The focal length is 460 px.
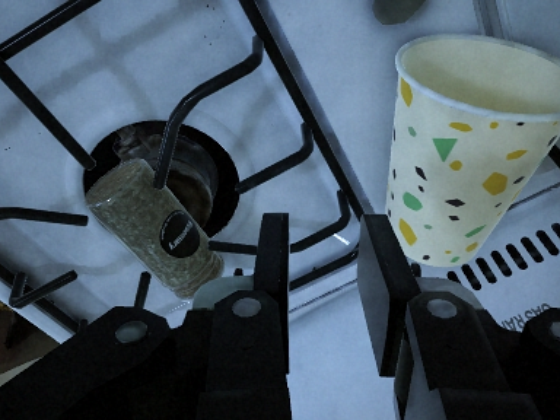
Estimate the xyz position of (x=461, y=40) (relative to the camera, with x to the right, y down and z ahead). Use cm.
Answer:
(10.1, -9.4, 25.2)

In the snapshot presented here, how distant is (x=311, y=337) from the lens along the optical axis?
0.338m

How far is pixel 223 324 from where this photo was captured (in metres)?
0.076

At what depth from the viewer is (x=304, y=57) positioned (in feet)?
0.816

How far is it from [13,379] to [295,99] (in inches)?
8.60

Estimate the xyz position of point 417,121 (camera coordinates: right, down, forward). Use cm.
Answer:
(6.6, -4.2, 21.6)

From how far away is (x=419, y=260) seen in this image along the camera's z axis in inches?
10.70

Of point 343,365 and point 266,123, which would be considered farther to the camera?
point 343,365

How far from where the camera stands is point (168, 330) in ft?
0.250

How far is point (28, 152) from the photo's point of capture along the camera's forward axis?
28.4cm

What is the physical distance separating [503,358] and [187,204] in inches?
9.76

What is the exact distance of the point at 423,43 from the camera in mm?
246

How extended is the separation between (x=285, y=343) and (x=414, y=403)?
0.029 m

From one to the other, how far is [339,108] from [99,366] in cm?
22.5

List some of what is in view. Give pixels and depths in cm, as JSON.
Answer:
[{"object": "container", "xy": [171, 247], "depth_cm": 26.7}, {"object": "black stove grate", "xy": [169, 140], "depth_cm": 23.5}, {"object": "speckled cream cup", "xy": [467, 168], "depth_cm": 21.3}]

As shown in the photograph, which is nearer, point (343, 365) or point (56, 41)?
point (56, 41)

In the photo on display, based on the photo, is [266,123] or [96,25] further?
[266,123]

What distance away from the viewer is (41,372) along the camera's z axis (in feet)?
0.219
